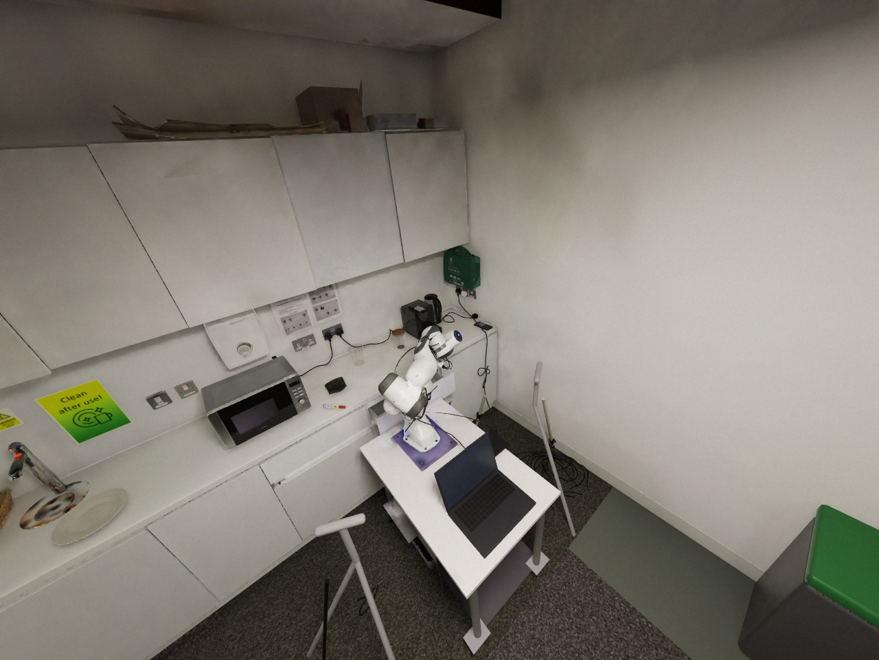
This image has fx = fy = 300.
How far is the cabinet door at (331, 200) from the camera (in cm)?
172.7
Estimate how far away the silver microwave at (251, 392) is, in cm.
172.5
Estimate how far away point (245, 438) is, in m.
1.59
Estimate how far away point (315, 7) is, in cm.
128.9
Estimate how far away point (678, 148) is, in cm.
123.5
